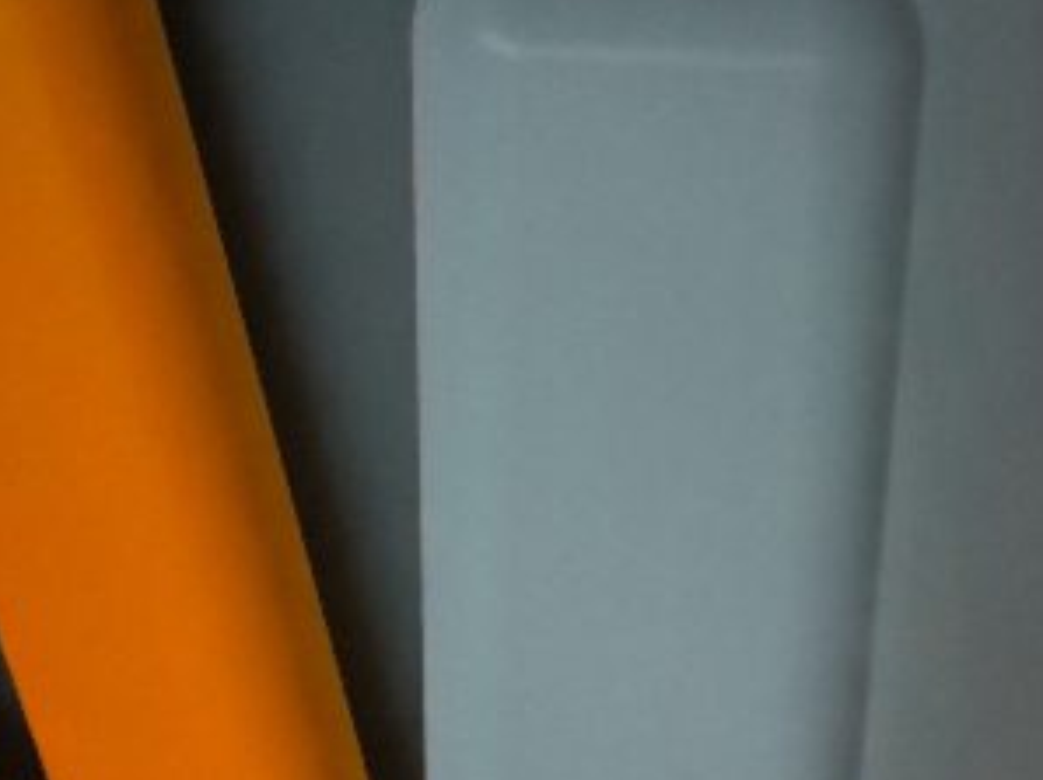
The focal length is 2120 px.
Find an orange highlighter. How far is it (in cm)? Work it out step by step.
Pixel: (152, 757)
Edges: (10, 673), (311, 573)
Span in pixels = sqrt((311 - 10)**2 + (673 - 573)**2) = 317 px
Real span ~ 1.4 cm
Depth = focal length * real span / span in pixels = 2120 * 1.4 / 317 = 9.4 cm
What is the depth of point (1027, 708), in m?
0.095
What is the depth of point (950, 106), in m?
0.084
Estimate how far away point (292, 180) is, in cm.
9.8
